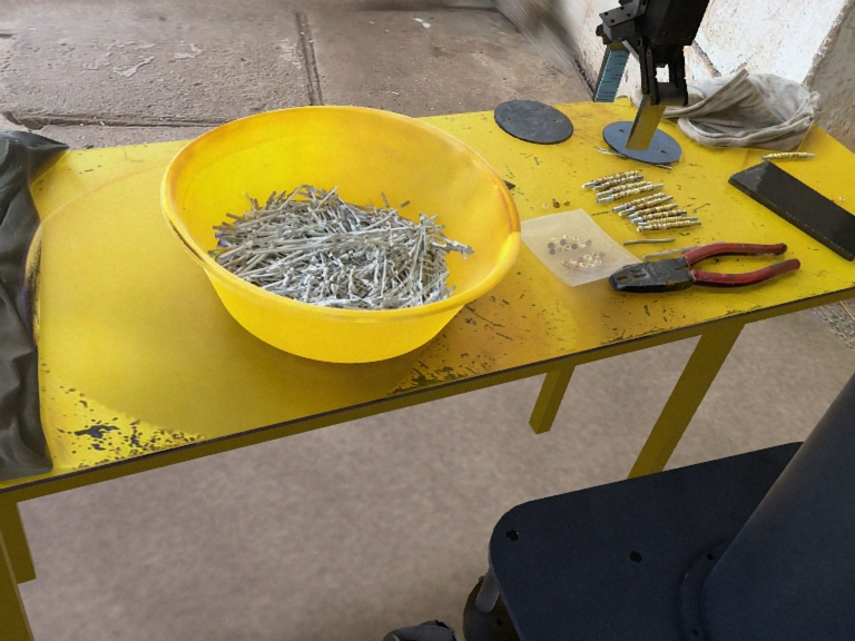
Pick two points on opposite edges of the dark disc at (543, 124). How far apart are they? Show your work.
Physical size ≈ 8.7 cm
Edge pixels: (494, 112), (573, 132)
Size in the image = sqrt((573 - 494)^2 + (132 - 112)^2) = 81 px
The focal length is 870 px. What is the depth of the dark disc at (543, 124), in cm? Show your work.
Depth = focal length * physical size / size in the image = 870 * 8.7 / 81 = 93.4 cm
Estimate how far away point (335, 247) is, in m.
0.678
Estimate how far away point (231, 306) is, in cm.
61.6
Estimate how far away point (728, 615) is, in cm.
75.6
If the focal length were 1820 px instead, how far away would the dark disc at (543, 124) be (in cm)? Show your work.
Depth = focal length * physical size / size in the image = 1820 * 8.7 / 81 = 195.5 cm
